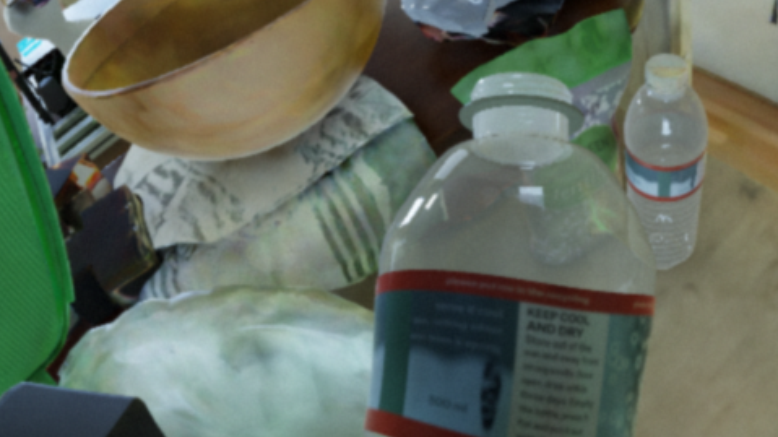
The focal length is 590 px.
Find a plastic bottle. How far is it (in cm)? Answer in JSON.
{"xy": [460, 312], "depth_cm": 11.9}
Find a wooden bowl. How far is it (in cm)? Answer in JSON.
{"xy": [315, 18], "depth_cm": 33.5}
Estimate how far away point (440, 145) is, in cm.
42.9
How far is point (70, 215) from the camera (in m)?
0.434
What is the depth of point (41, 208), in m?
0.238
